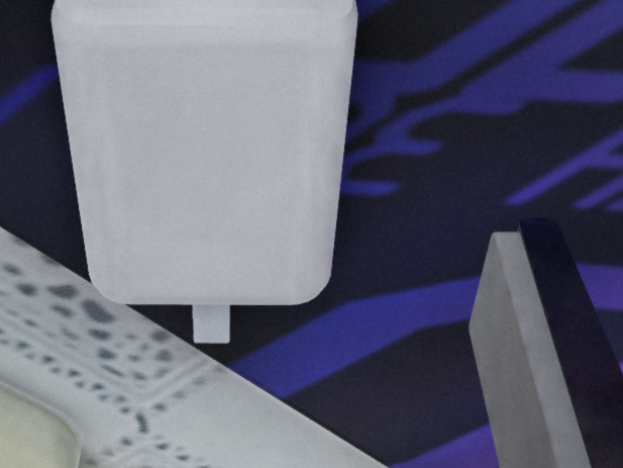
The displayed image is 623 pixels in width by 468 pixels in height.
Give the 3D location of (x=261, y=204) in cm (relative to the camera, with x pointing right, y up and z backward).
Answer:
(-0.7, 0.4, -13.7)

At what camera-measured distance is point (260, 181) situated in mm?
133

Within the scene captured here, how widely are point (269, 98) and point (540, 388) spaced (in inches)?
2.02

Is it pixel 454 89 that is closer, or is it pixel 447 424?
pixel 454 89

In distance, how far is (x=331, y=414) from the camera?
223 mm

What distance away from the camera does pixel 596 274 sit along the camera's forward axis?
7.60 inches

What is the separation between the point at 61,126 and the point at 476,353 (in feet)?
0.267

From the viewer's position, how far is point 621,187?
0.177 meters

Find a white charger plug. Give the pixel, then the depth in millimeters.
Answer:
(215, 214), 137 millimeters

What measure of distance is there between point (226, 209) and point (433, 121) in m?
0.045

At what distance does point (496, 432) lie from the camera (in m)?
0.109

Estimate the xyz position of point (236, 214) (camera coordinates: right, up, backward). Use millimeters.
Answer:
(-11, 3, -138)

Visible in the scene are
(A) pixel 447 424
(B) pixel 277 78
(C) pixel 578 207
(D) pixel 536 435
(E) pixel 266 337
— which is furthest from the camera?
(A) pixel 447 424

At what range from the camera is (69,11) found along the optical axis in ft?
0.380

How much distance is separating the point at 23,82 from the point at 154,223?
3.6 cm

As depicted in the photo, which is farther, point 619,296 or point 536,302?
point 619,296

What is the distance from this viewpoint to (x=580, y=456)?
0.294ft

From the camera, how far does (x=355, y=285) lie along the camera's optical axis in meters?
0.192
